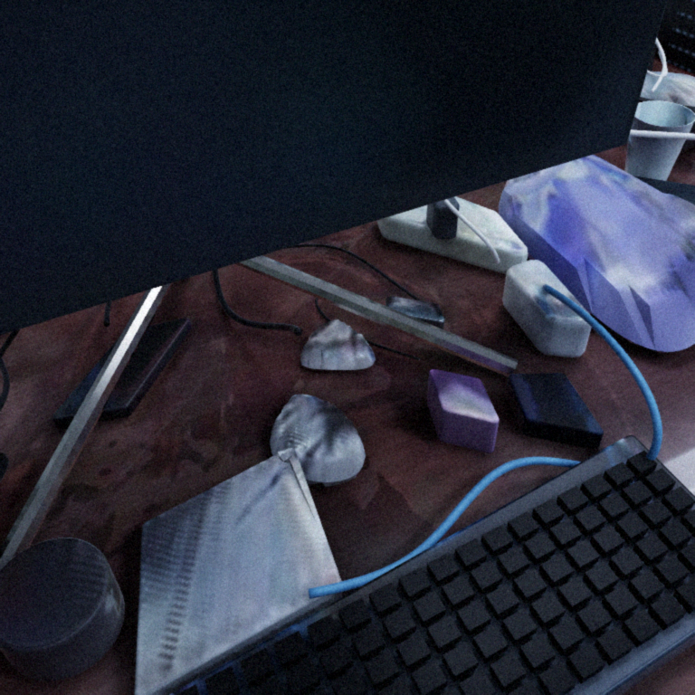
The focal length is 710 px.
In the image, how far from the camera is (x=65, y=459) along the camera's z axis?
497 mm

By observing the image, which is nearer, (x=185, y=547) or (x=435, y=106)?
(x=185, y=547)

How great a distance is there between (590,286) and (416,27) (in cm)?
29.4

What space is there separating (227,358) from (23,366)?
0.581 feet

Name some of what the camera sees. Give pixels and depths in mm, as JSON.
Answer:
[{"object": "black rectangular block", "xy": [550, 417], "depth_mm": 533}, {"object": "purple box", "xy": [447, 395], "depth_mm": 529}, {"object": "round speaker", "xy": [56, 642], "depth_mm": 391}]

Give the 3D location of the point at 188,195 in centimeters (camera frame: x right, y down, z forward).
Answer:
(-10.4, -9.9, 46.4)

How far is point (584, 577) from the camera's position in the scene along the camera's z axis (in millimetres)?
428

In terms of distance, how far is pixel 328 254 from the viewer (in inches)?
28.81

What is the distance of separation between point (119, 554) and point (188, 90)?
303mm

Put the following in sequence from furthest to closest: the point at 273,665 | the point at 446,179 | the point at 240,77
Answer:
the point at 446,179 → the point at 240,77 → the point at 273,665

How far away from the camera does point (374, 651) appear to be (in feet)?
1.30

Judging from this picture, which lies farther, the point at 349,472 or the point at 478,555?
the point at 349,472

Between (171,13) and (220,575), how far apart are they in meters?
0.33

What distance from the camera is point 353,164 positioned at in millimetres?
503

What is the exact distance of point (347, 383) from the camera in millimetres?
593

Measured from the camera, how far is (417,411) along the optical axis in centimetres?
56.8

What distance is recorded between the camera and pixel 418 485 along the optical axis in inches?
20.24

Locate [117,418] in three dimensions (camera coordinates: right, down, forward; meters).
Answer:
(-0.184, 0.057, 0.567)
